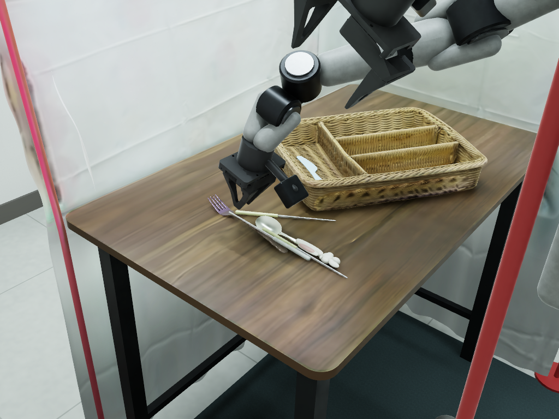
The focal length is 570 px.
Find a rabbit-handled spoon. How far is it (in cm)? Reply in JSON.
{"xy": [328, 257], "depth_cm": 94.9}
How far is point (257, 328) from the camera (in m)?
0.820
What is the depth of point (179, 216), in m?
1.065
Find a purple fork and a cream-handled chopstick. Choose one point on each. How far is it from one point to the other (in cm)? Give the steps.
Purple fork: pixel (276, 245), depth ≈ 98.6 cm
Cream-handled chopstick: pixel (239, 211), depth ≈ 107.1 cm
Difference across the image ≈ 8.9 cm
Depth difference = 107.1 − 98.6 = 8.5 cm
Total distance = √(difference across the image² + depth difference²) = √(8.9² + 8.5²) = 12.3 cm
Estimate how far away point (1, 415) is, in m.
1.559
